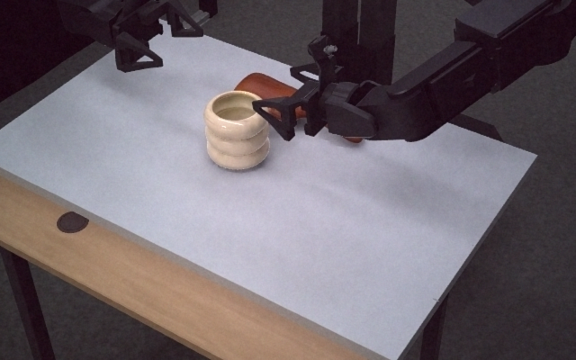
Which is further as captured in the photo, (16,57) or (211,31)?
(211,31)

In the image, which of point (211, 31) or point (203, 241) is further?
point (211, 31)

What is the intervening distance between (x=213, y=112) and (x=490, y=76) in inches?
17.07

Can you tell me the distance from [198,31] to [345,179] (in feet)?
1.122

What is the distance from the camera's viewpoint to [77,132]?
155.7 centimetres

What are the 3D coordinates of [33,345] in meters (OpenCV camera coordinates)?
(-0.480, 0.312, 1.714)

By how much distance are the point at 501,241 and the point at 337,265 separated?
1.139m

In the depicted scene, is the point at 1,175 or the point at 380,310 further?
the point at 1,175

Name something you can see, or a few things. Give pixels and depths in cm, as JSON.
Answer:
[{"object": "cream ringed container", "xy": [238, 123], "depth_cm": 141.5}]

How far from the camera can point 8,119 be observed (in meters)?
2.758

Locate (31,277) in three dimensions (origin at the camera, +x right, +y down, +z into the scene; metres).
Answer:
(-0.456, 0.173, 1.611)

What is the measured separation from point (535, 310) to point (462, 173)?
83.6cm

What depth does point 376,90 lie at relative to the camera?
4.209ft

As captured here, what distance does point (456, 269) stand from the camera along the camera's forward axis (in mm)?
1310

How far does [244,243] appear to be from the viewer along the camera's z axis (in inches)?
53.28

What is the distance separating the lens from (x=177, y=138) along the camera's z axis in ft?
5.063

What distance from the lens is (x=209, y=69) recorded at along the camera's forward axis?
1696 mm

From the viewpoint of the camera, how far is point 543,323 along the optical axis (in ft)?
7.036
